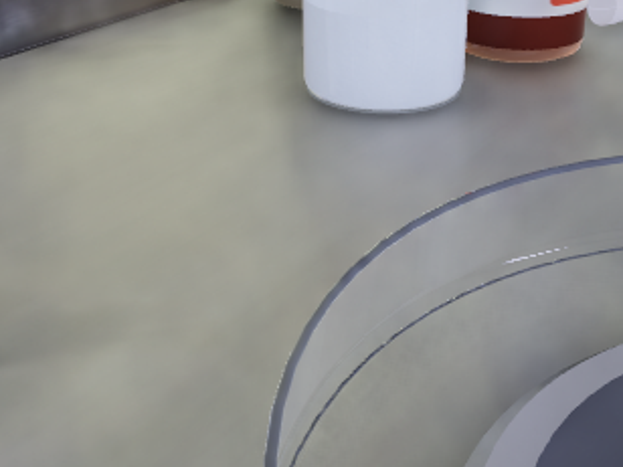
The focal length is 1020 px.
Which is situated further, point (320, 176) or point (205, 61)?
point (205, 61)

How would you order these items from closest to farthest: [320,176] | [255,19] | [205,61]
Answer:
[320,176]
[205,61]
[255,19]

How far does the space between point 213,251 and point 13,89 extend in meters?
0.15

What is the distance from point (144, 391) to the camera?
0.21 metres

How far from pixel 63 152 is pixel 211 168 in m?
0.05

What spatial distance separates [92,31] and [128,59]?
46mm

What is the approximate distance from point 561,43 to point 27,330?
0.25 meters

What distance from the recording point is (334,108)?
14.05 inches

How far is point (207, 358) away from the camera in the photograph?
22.0 centimetres

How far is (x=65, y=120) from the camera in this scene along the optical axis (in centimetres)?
34.8

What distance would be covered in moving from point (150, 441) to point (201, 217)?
95 millimetres

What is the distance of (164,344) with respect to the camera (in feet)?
0.74

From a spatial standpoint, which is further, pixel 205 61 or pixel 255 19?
pixel 255 19

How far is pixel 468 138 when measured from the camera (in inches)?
13.02

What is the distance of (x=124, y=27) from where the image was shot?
44.9 cm

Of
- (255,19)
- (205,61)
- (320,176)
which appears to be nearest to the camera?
(320,176)

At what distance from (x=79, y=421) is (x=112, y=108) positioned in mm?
177

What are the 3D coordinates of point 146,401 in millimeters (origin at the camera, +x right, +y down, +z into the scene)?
(-33, 33, 207)

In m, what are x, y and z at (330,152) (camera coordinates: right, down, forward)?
(0.006, -0.026, 0.321)

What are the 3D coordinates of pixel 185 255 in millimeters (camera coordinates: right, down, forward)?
(-32, 6, 261)

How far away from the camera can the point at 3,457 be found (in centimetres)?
19.3

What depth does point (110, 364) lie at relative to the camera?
0.22m
